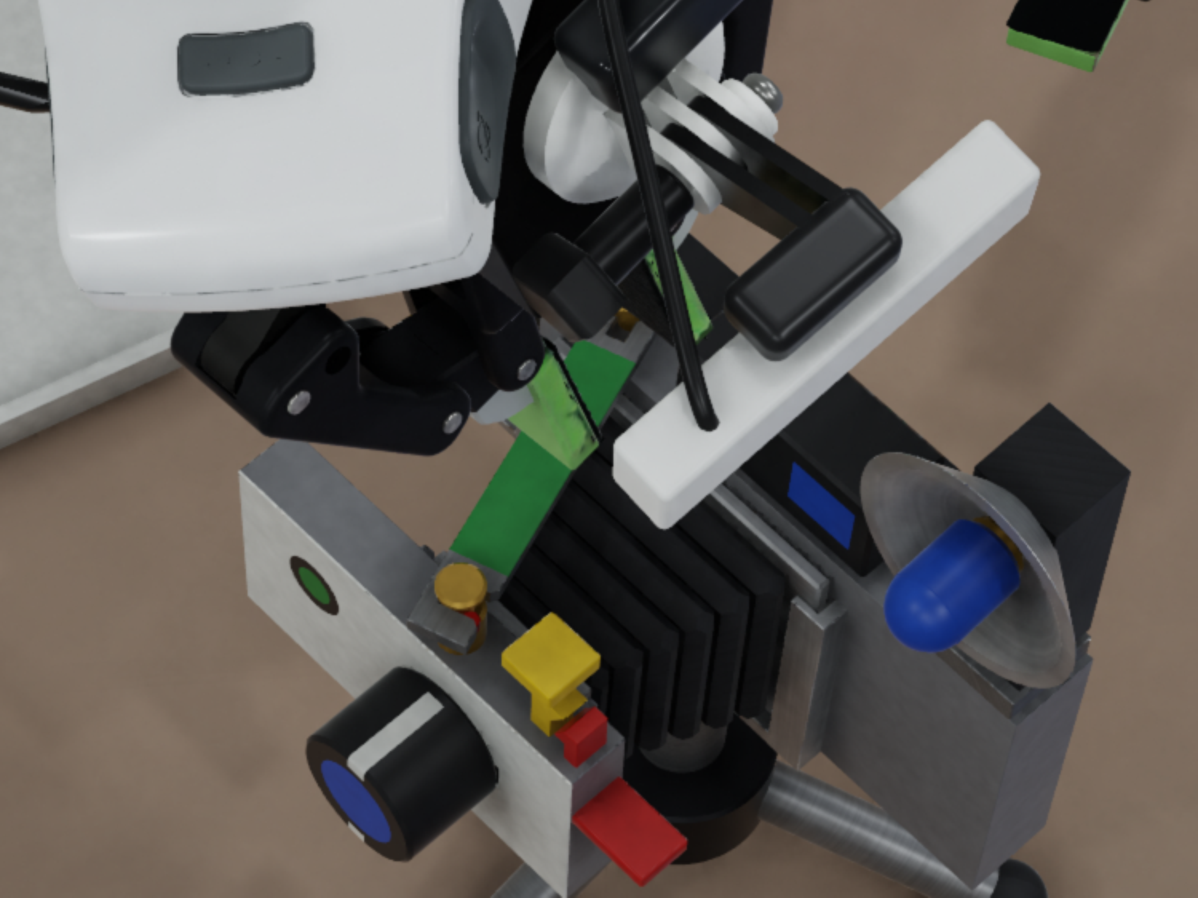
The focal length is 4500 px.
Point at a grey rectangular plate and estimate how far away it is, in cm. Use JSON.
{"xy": [503, 687], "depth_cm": 94.4}
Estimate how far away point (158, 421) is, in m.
1.187
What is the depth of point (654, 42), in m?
0.699
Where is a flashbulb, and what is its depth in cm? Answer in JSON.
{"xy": [933, 604], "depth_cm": 87.2}
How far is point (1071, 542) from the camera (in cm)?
88.3
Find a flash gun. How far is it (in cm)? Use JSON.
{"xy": [1031, 496], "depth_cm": 87.9}
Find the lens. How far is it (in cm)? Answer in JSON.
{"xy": [412, 775], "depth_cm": 94.6}
